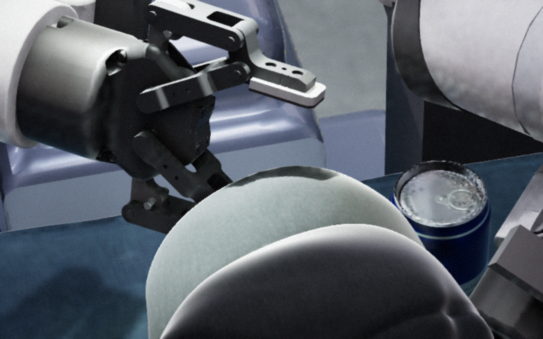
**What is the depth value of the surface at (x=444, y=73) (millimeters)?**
974 mm

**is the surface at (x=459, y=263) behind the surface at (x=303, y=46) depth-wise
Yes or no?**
no

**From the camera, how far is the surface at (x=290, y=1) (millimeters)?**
2656 mm

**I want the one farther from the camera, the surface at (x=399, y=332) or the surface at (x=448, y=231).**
the surface at (x=448, y=231)

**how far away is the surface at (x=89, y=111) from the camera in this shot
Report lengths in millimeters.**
948 mm

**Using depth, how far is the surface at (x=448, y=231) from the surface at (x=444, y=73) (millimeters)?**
120 mm

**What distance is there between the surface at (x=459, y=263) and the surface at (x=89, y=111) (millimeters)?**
264 mm

